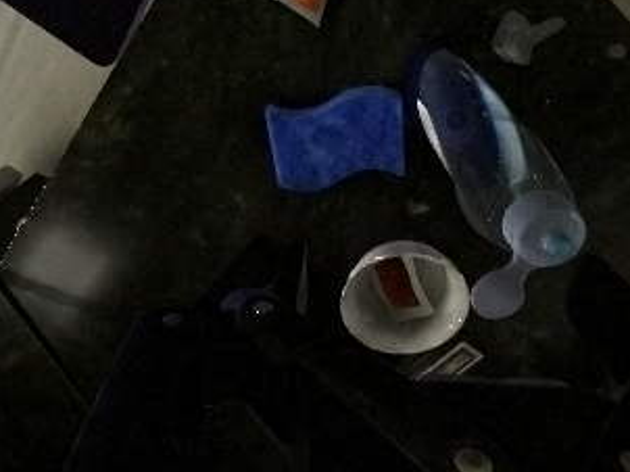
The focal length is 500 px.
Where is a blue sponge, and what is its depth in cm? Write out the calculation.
Pixel: (347, 149)
Opposite edges: (271, 149), (402, 127)
Size in the image = √((402 - 271)² + (149 - 127)²) = 133 px
Actual size ≈ 11.0 cm
Distance from the camera = focal length · actual size / size in the image = 500 · 11.0 / 133 = 41.4 cm
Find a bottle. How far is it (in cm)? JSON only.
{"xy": [478, 130], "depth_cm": 23.7}
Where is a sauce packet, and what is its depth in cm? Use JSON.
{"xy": [399, 293], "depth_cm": 50.0}
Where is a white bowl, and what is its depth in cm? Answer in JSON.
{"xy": [361, 291], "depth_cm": 49.9}
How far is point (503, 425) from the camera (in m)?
0.09
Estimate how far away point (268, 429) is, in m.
0.11
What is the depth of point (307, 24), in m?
0.39
